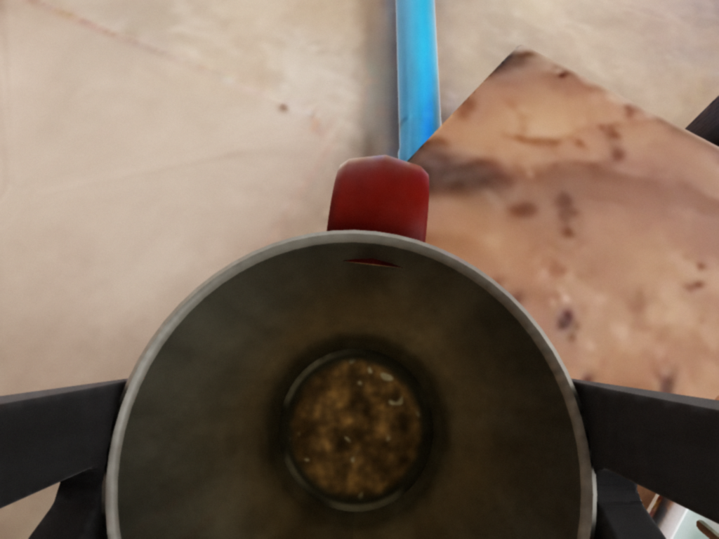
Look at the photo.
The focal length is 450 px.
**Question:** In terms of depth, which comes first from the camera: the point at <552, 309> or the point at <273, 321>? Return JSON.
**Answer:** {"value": "point at <273, 321>"}

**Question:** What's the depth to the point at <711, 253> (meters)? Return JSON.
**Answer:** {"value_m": 0.215}

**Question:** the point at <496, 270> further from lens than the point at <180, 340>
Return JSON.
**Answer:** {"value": true}

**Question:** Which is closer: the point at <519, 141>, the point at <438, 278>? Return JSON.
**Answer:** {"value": "point at <438, 278>"}

